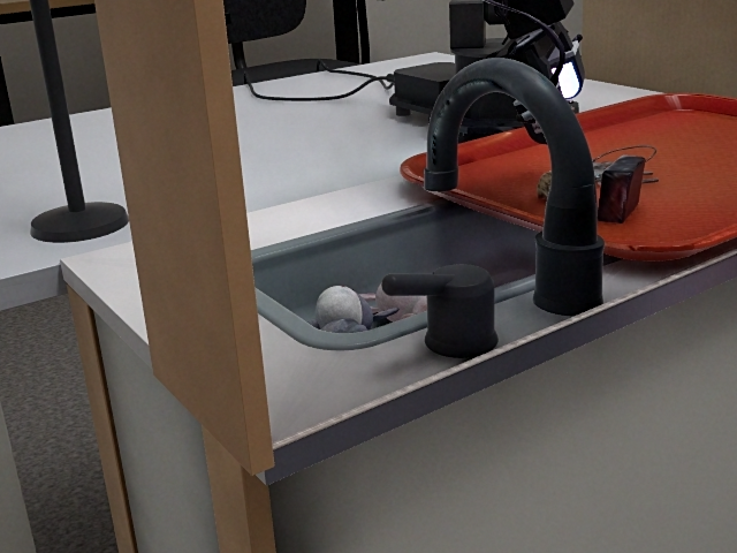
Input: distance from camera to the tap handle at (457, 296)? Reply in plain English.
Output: 19.9 in from the camera.
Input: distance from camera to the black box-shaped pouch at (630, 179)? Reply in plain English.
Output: 26.3 in from the camera.
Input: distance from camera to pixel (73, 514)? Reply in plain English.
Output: 64.2 in from the camera.
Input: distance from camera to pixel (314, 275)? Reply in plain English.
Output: 27.5 in from the camera.
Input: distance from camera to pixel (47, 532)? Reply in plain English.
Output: 62.4 in from the camera.
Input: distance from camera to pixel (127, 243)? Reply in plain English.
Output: 28.3 in from the camera.
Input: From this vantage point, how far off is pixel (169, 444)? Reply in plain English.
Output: I'd say 23.1 in.
